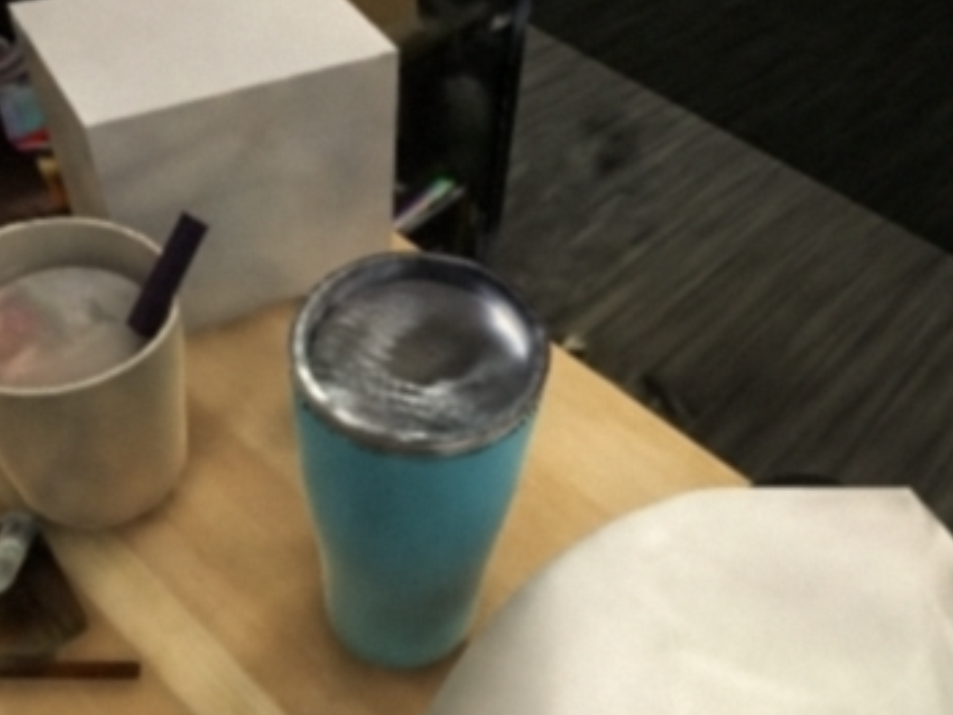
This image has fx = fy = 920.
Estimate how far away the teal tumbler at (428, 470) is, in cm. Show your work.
Actual size ≈ 7.5 cm
Edges: (300, 462), (519, 477)
Size in pixels = sqrt((519 - 300)^2 + (477 - 462)^2) = 220 px
Distance from the camera = focal length * actual size / size in pixels = 920 * 7.5 / 220 = 31.4 cm
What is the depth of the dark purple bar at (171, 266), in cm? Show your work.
Actual size ≈ 5.4 cm
Edges: (138, 333), (196, 216)
Size in pixels = sqrt((196 - 138)^2 + (333 - 216)^2) = 131 px
Distance from the camera = focal length * actual size / size in pixels = 920 * 5.4 / 131 = 37.9 cm
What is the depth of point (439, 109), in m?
1.506
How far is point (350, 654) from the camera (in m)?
0.417
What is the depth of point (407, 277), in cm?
33.1
